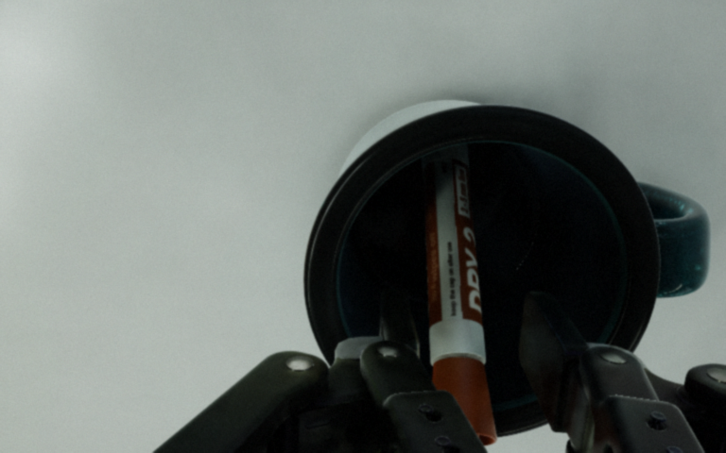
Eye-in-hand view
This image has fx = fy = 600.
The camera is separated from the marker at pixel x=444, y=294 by 189 millimeters.
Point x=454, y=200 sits 207 millimeters from the camera.
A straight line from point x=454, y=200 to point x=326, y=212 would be 58 millimeters long.
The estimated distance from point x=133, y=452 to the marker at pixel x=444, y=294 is 198 millimeters.
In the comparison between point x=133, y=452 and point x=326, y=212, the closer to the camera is point x=326, y=212.
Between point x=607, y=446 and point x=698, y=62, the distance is 202 millimeters.
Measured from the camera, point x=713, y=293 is 272 millimeters away.
